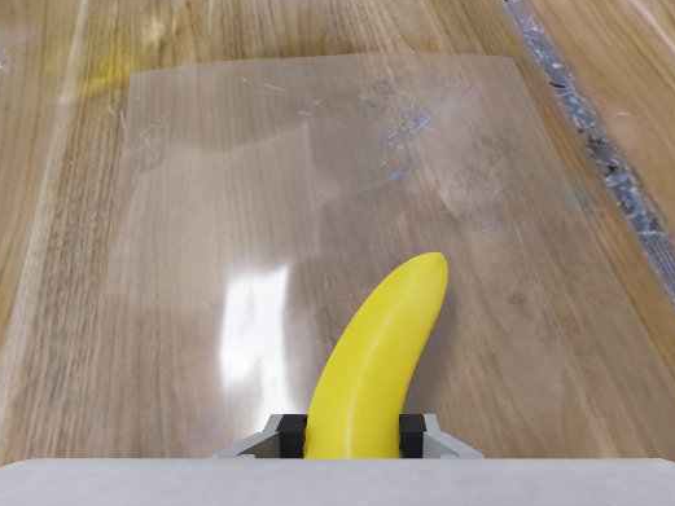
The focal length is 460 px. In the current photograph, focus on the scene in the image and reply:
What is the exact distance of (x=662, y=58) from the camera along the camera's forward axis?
332 mm

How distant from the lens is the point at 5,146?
0.336 metres

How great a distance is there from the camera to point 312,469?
120 millimetres

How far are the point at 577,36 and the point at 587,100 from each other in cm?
7.3

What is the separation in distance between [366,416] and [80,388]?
0.509ft

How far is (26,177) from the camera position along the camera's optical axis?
31.8 centimetres

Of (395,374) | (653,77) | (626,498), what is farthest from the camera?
(653,77)

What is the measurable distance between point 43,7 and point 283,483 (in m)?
0.467

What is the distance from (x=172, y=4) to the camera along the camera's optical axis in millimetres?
415

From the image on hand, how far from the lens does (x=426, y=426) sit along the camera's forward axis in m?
0.159

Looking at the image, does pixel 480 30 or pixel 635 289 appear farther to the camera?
pixel 480 30

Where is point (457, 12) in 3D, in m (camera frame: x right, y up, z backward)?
(0.102, 0.196, -0.381)

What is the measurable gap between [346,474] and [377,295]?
0.300 feet

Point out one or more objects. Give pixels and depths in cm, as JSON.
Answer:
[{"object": "yellow banana", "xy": [360, 374], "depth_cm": 17.2}]

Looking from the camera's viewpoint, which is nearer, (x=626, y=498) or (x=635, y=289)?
(x=626, y=498)

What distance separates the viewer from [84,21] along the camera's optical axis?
1.345 feet

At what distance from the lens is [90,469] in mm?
126

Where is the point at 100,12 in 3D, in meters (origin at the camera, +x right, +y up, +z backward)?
(-0.192, 0.197, -0.416)
